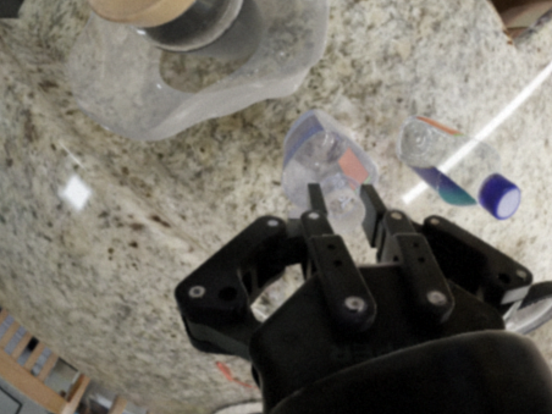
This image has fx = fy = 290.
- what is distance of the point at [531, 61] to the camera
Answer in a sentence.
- From the viewpoint of this photo, the point at [531, 61] is 0.251 m away.
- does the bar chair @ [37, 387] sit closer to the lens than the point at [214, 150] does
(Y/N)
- N
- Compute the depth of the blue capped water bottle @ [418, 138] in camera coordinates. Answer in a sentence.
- The distance from the camera to the blue capped water bottle @ [418, 138] is 0.260 m.
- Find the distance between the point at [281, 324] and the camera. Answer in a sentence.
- The point at [281, 324] appears at a camera distance of 0.076 m.
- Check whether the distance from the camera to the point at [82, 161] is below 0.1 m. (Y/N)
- N
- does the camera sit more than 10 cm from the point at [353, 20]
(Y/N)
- Y
